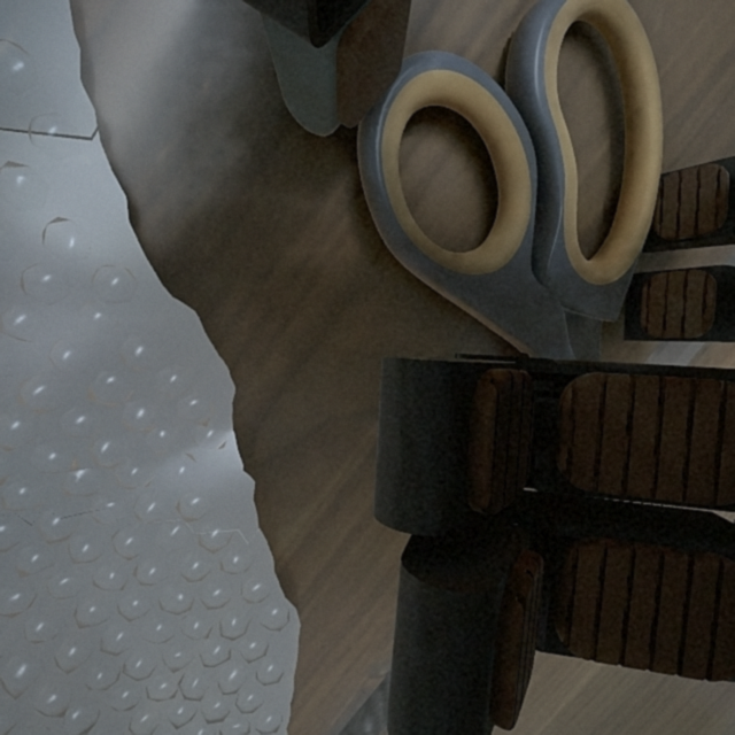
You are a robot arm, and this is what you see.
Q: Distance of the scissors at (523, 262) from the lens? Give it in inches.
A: Close to 4.2 in.
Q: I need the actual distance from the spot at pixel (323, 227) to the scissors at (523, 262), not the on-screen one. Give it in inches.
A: About 2.0 in apart.
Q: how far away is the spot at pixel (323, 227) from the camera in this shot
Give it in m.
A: I'd say 0.105 m.
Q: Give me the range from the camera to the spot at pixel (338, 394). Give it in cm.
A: Close to 11.9 cm.
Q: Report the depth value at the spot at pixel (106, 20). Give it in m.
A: It's about 0.082 m away.
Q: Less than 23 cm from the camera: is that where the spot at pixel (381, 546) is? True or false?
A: True.
